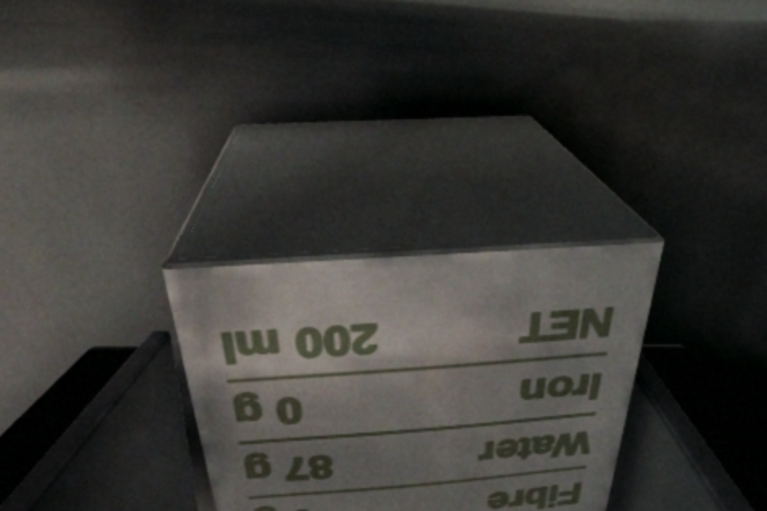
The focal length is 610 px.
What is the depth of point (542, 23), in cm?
6.8
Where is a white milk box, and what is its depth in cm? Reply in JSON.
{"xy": [470, 294], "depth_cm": 4.6}
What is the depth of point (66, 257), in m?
0.077
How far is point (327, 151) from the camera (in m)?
0.065
